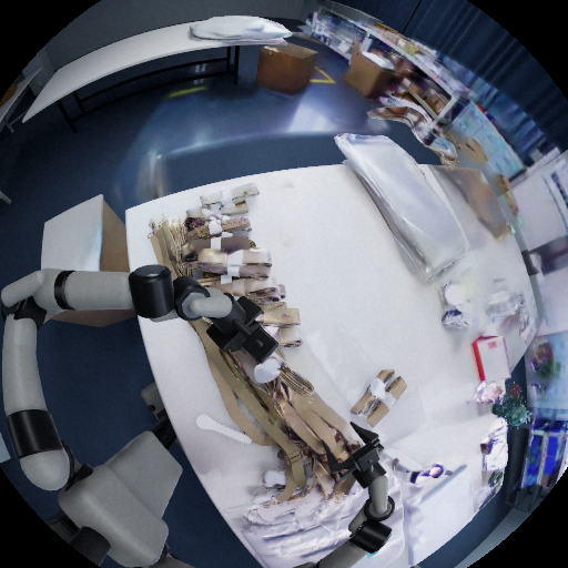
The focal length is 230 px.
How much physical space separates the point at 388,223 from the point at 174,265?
0.80 m

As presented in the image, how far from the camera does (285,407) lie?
0.60m

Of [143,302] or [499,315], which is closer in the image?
[143,302]

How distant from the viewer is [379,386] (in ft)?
2.12

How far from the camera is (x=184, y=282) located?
320 mm

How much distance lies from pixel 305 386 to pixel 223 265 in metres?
0.35

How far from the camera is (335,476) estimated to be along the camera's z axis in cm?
54.2

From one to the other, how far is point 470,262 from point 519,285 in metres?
0.70

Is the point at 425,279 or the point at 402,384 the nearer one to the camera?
the point at 402,384

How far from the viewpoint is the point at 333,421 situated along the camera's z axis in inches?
24.04

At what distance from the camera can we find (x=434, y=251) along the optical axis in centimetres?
78.9

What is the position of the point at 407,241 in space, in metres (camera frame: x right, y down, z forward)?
(0.486, -0.168, 0.816)

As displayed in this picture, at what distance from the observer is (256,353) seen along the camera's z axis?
1.099 ft

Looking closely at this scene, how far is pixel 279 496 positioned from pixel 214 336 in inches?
23.66

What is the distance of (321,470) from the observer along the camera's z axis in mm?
545

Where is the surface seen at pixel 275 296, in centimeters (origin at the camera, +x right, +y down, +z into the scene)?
(-2.1, 3.2, 58.8)

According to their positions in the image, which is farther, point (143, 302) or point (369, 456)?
point (369, 456)
